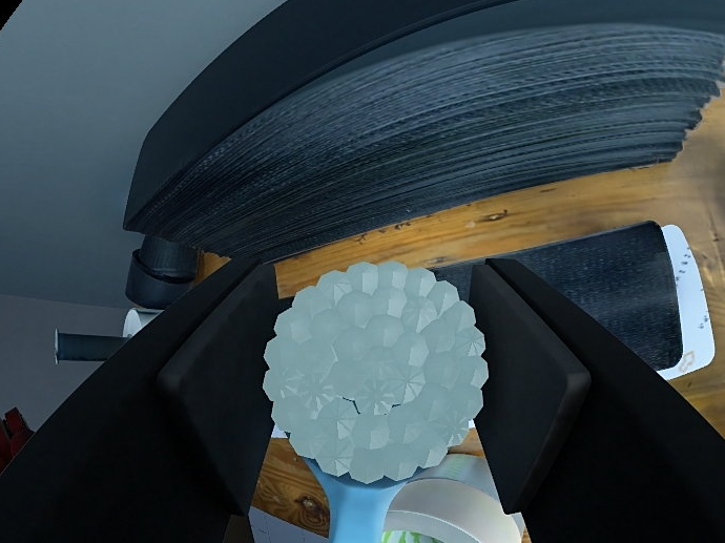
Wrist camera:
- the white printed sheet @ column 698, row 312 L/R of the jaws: right
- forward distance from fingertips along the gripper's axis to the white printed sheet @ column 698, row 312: 64 millimeters
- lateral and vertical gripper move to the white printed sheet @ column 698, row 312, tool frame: right 216 millimeters; down 39 millimeters
